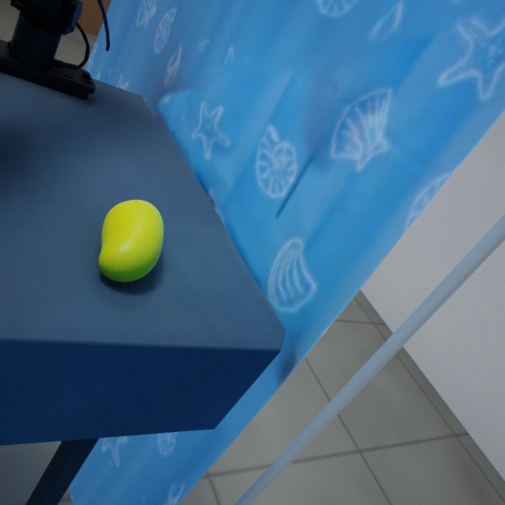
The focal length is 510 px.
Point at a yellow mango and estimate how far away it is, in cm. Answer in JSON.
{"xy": [121, 253], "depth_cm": 50.1}
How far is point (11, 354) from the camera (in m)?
0.421
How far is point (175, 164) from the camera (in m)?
0.825
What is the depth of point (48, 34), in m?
0.751
